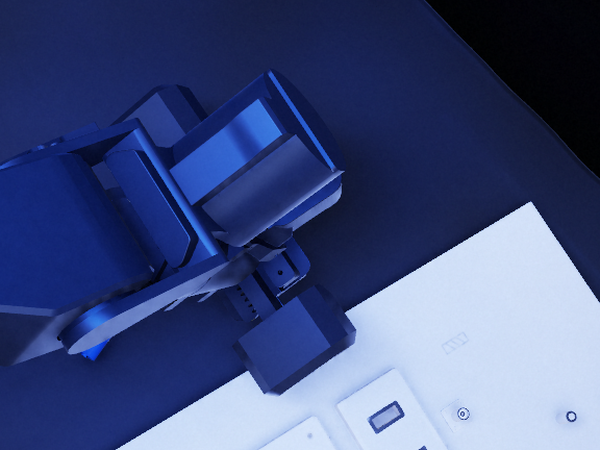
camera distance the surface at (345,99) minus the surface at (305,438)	91 mm.
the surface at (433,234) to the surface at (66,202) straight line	373 mm.
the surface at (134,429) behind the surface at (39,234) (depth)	266 mm.
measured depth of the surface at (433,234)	676 mm.
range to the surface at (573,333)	661 mm.
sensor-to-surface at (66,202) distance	355 mm.
